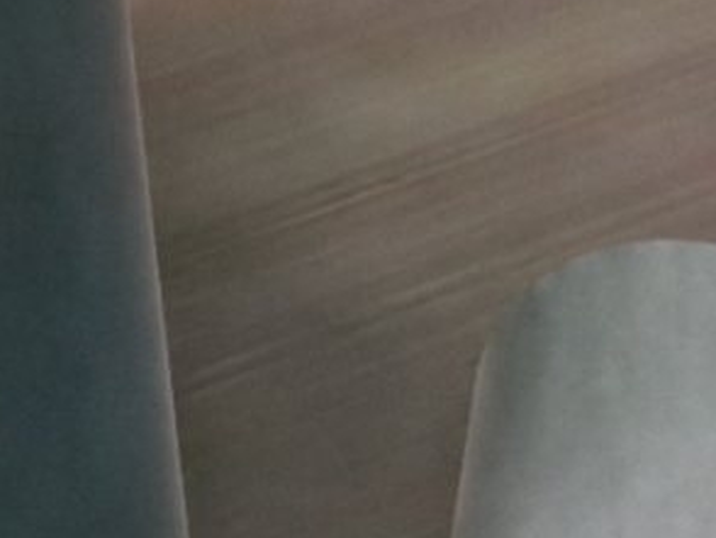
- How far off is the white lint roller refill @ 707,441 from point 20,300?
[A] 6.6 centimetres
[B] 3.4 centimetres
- [A]
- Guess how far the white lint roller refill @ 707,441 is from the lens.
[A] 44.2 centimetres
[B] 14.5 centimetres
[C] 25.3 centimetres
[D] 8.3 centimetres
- [C]
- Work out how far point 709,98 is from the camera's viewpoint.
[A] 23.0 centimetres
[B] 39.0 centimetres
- [B]
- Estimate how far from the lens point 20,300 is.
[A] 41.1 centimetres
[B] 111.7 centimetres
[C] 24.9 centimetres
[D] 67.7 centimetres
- [C]
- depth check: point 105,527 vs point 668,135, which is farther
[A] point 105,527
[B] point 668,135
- [B]
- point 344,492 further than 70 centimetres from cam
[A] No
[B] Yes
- [A]
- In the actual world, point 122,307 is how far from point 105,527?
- 2.3 centimetres
